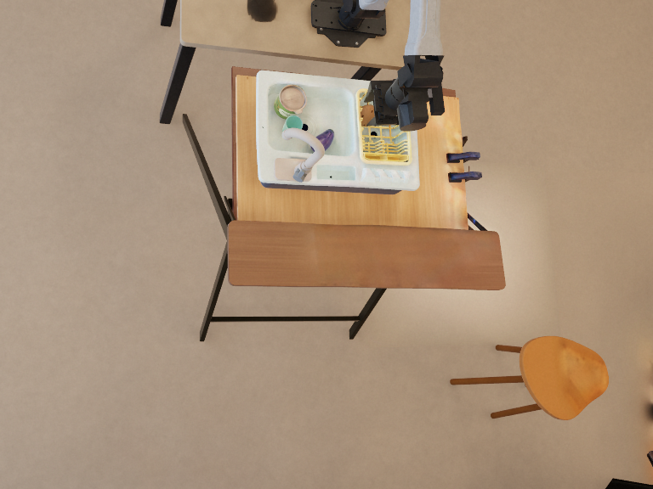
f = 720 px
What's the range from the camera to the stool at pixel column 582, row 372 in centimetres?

221 centimeters

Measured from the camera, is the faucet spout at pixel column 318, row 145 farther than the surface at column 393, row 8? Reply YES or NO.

NO

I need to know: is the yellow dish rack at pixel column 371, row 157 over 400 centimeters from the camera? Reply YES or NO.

NO

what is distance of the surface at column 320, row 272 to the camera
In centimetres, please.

158 centimeters

